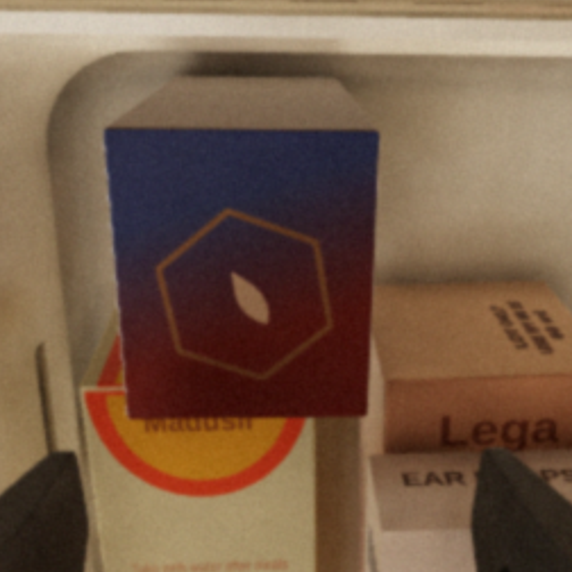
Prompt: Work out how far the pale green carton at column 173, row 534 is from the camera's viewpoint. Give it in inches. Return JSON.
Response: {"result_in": 7.1}

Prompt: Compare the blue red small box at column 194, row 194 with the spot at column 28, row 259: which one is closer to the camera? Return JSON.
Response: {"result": "blue red small box at column 194, row 194"}

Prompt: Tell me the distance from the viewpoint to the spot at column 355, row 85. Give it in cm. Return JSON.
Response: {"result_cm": 20.0}

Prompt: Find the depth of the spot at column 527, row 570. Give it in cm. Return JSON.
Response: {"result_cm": 8.8}

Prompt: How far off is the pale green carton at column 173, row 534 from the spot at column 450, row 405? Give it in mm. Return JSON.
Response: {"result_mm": 65}

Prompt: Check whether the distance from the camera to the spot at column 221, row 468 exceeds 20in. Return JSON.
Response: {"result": false}

